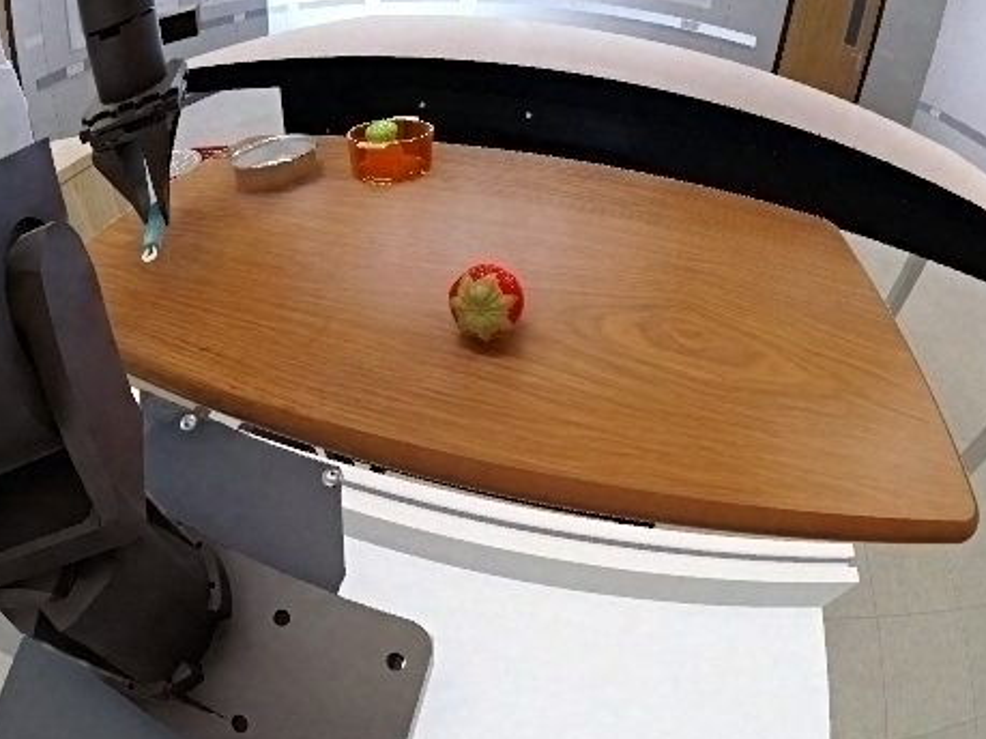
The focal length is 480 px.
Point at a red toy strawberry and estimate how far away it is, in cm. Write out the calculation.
Pixel: (480, 303)
Endpoints: (470, 268), (503, 334)
Size in pixels = sqrt((503 - 470)^2 + (334 - 268)^2) = 74 px
Actual size: about 3.8 cm
Distance = focal length * actual size / size in pixels = 480 * 3.8 / 74 = 24.6 cm
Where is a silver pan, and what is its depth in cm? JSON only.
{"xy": [280, 151], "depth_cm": 43.6}
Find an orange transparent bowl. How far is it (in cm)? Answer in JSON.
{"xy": [409, 160], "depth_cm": 39.9}
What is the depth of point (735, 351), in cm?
27.6
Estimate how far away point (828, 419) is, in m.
0.239
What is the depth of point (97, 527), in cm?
6.2
